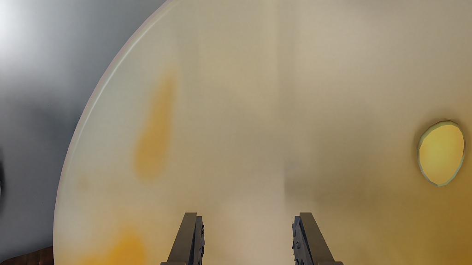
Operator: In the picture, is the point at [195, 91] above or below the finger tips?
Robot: above
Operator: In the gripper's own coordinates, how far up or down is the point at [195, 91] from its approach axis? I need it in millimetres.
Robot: up 43 millimetres
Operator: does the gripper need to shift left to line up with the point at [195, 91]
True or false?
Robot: true
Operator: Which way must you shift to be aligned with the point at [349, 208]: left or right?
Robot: right
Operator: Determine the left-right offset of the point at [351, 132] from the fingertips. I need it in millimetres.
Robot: right 49 millimetres
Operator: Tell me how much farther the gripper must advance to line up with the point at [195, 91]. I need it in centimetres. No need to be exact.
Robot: 5 centimetres
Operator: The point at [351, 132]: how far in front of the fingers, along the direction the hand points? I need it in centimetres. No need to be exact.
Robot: 5 centimetres
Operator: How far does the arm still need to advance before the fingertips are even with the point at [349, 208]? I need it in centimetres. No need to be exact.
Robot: 5 centimetres
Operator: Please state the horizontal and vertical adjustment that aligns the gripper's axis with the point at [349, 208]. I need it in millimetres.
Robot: right 51 millimetres and down 16 millimetres
